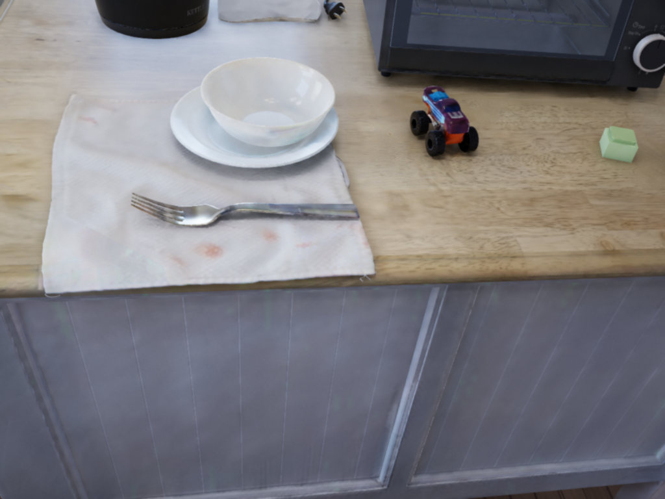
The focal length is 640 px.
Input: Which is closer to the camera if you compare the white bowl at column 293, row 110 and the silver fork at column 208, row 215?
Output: The silver fork.
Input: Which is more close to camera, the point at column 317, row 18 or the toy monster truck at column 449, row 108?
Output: The toy monster truck at column 449, row 108.
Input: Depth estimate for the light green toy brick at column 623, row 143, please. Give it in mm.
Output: 697mm.
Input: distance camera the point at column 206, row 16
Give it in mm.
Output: 860mm.
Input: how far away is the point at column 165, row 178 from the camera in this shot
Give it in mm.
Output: 602mm.
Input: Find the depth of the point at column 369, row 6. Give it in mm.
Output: 846mm.
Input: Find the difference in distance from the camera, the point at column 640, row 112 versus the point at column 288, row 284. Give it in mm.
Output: 260mm.
